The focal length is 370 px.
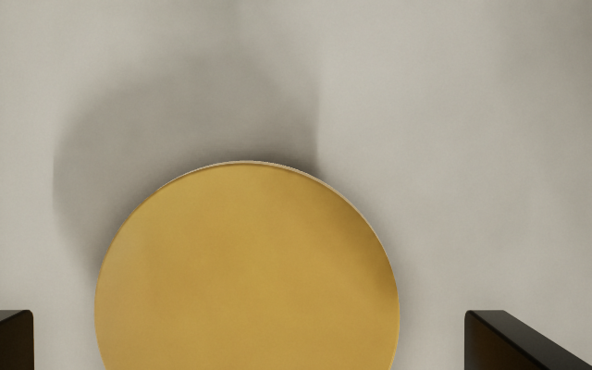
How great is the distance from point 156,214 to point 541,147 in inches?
4.04

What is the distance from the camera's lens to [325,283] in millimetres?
84

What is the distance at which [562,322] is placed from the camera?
10.4 centimetres

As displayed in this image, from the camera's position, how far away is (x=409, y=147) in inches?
4.01

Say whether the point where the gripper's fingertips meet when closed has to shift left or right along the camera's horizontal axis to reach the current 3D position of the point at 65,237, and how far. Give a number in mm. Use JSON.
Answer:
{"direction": "left", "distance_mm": 56}

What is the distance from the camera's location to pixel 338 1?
0.10 metres

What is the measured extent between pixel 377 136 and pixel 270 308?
2.11 inches

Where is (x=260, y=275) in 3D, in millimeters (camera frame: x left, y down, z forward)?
(8, 21, 84)

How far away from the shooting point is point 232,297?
0.08 meters

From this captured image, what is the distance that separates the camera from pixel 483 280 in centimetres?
10.4

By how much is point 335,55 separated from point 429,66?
0.03 m

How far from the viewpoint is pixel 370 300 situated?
0.275 feet

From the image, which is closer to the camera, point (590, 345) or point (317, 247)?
point (317, 247)

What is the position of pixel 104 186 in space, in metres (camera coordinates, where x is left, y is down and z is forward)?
(0.054, 0.000, 0.103)

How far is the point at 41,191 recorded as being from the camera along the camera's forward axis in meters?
0.10

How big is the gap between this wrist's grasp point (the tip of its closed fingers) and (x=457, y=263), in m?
0.06

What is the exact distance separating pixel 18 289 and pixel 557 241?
0.15 metres

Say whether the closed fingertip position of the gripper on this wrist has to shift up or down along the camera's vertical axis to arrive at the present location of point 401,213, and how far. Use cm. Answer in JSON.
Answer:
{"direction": "up", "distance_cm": 2.6}

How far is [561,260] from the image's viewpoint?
103mm

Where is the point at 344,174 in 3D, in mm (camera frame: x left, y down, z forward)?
(-14, -3, 102)

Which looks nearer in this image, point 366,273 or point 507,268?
point 366,273

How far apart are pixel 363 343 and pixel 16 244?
99 millimetres

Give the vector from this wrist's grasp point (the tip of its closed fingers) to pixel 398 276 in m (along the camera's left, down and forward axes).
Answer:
(-0.038, -0.008, 0.018)
